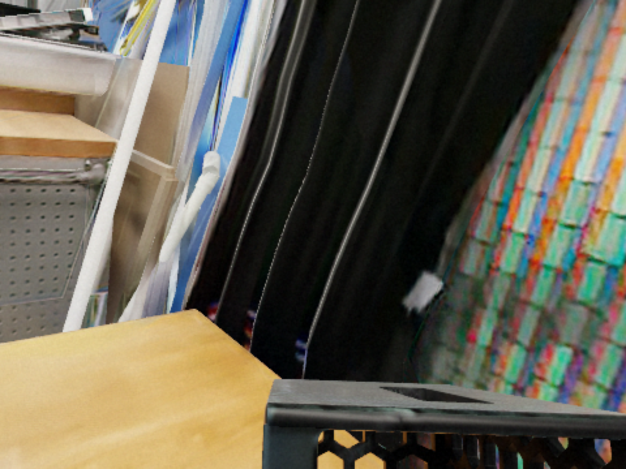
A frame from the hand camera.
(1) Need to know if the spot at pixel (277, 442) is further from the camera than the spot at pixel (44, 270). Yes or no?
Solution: No.
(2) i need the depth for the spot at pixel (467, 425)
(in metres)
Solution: 0.111
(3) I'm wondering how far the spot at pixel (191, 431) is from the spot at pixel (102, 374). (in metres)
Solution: 0.098
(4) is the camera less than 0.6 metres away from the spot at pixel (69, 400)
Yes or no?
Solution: Yes.
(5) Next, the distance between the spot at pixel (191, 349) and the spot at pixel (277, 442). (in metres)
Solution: 0.395
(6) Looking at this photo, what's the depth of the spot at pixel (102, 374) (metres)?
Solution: 0.421
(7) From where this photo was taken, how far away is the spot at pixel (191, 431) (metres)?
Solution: 0.376
